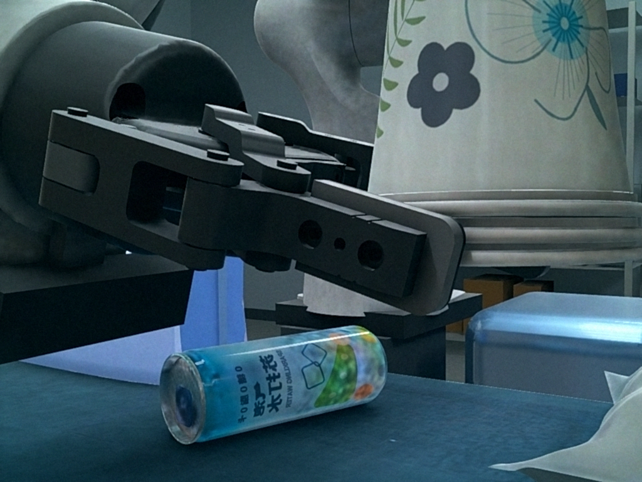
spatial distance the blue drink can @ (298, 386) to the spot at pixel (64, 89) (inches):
10.9
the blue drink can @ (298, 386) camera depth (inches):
18.3
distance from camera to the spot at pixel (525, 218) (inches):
6.4
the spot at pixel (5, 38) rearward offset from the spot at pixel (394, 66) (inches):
2.4
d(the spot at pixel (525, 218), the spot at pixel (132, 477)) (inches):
11.8
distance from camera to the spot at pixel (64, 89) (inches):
9.2
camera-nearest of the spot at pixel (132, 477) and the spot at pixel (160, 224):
spot at pixel (160, 224)
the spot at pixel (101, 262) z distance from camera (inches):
11.5
